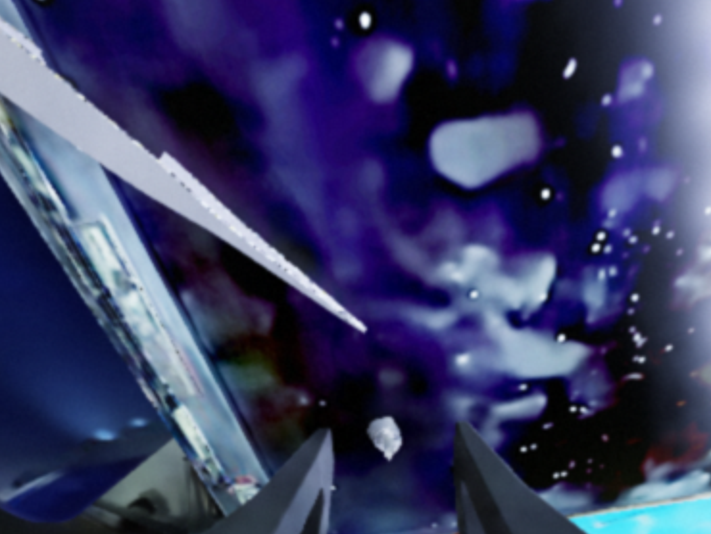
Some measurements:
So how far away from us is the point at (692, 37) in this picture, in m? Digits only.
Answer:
0.075
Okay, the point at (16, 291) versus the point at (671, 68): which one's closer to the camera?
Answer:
point at (671, 68)
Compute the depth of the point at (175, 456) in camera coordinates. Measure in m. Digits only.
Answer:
1.183
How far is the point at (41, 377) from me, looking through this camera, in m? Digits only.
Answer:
0.597
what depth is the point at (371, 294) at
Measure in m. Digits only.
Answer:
0.099
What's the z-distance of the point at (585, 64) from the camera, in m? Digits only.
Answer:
0.079
